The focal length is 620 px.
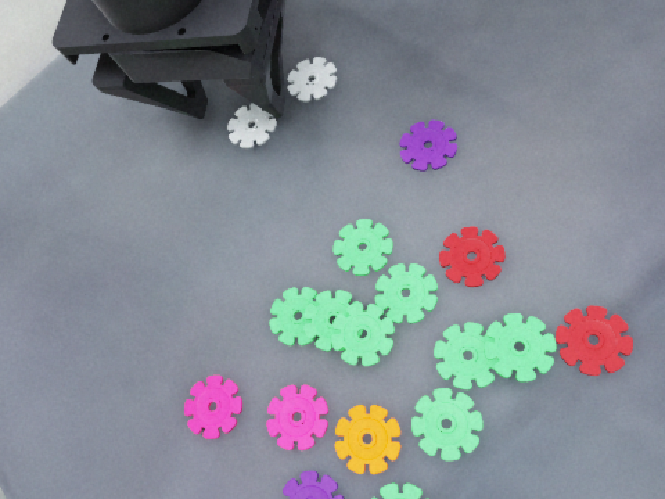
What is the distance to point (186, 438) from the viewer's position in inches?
12.61

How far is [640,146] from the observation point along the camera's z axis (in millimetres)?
318

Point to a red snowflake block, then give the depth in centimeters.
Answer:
(457,255), 31.8 centimeters

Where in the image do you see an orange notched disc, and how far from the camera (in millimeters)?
(367,422), 298 millimeters

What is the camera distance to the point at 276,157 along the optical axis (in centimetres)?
37.3

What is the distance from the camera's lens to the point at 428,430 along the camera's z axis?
290 mm

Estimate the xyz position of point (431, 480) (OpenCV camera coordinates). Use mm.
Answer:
(45, 105, 283)

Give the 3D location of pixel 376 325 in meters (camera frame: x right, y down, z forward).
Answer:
(0.022, 0.038, 0.313)

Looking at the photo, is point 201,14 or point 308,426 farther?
point 308,426

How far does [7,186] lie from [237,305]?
0.20 metres

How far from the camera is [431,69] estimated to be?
0.37m

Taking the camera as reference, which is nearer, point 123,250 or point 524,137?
point 524,137

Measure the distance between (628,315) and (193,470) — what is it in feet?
0.73

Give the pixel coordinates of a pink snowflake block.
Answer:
[290,433]

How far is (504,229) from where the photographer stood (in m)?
0.32

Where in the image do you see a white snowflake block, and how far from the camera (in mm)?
(262, 117), 385 mm

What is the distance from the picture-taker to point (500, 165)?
0.33 meters

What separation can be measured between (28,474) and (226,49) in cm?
25.1

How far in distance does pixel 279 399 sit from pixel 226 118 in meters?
0.18

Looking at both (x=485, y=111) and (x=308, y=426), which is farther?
(x=485, y=111)

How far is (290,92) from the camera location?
1.267 ft

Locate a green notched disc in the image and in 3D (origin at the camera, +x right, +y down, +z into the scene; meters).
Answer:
[398, 308], at (0.033, 0.030, 0.316)
